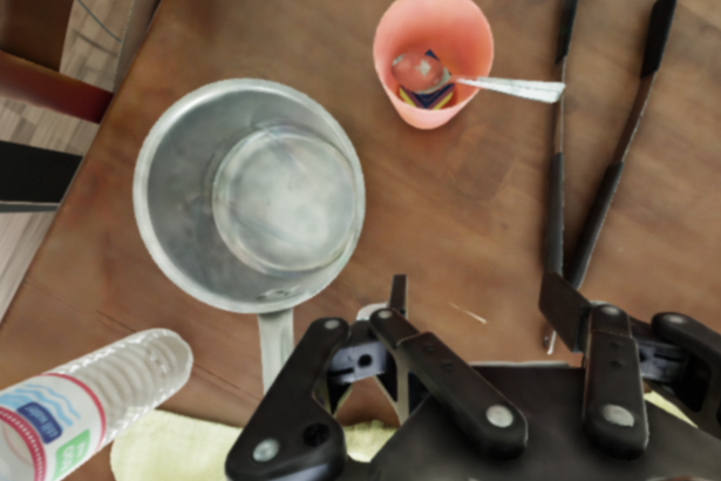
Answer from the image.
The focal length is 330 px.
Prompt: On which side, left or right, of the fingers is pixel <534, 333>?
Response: right

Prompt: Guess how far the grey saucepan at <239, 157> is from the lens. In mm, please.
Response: 290 mm

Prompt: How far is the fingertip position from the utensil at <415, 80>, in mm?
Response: 162 mm

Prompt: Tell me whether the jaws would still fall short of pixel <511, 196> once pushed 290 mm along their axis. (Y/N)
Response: N

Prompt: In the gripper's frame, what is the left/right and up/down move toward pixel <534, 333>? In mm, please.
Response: right by 87 mm, down by 104 mm

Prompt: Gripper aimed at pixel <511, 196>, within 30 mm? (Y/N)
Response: N

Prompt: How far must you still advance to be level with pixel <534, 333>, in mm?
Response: 109 mm

